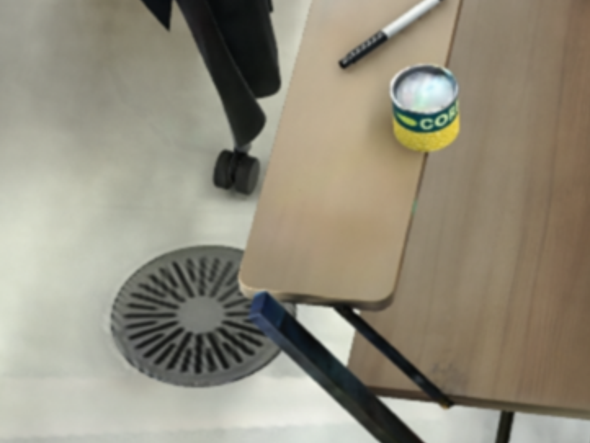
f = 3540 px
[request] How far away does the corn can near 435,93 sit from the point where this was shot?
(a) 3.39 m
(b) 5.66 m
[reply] (a)
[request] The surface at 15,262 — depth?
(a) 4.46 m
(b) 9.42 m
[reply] (a)
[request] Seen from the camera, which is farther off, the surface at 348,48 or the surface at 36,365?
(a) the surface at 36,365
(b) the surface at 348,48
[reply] (a)
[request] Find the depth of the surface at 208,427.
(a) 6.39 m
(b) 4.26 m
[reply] (b)
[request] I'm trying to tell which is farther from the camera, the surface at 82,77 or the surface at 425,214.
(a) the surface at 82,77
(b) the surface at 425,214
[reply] (a)
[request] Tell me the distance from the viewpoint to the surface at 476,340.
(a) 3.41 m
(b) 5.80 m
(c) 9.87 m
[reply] (a)
